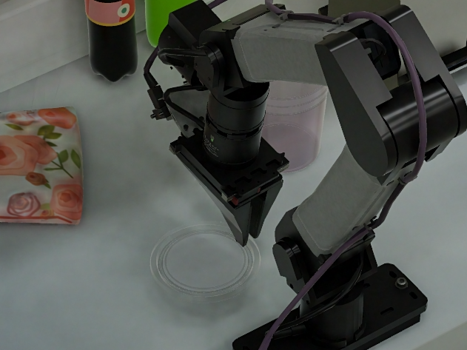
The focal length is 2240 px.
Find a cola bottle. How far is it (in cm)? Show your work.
Location: (115, 29)
Endpoints: (88, 41), (136, 38)
Size in pixels = √((136 - 88)² + (41 - 38)²) = 48 px
Real size ≈ 5.4 cm
Depth = focal length · real size / size in pixels = 2240 · 5.4 / 48 = 252.0 cm
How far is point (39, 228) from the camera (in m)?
2.360
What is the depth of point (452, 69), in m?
2.527
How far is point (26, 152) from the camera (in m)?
2.409
